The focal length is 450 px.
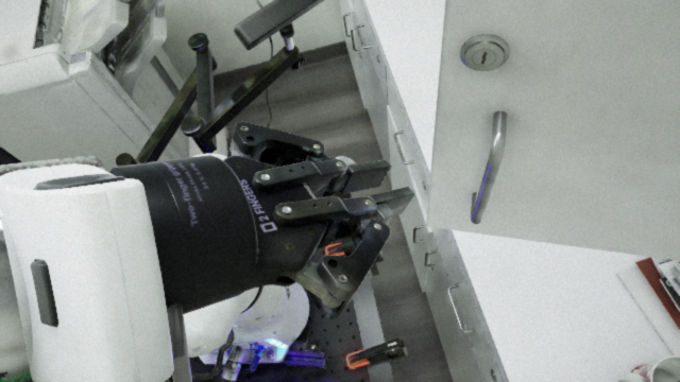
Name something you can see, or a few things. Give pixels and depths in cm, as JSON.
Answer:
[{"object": "drawer", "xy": [422, 176], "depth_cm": 110.6}]

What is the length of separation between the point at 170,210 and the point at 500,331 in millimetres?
779

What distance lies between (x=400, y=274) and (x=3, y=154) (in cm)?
143.2

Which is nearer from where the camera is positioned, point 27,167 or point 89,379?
point 89,379

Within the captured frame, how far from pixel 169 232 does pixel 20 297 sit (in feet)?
0.176

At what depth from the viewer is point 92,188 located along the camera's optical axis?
0.406 ft

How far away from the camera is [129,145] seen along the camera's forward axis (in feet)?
4.944

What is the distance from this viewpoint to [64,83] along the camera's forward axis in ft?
4.058

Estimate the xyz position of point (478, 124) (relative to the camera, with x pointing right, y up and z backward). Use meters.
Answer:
(0.088, 0.042, -0.281)

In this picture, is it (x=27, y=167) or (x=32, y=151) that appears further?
(x=32, y=151)

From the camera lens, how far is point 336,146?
6.964 feet

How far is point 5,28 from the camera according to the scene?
126.0 cm

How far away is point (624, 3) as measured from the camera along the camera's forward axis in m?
0.191

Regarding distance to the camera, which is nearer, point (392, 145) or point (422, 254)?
point (422, 254)

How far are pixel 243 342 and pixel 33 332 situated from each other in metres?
0.642

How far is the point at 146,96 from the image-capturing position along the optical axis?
5.407 ft

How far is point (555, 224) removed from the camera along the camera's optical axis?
37.4 centimetres

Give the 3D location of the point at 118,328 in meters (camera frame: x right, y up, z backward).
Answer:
(-0.062, -0.038, -0.124)
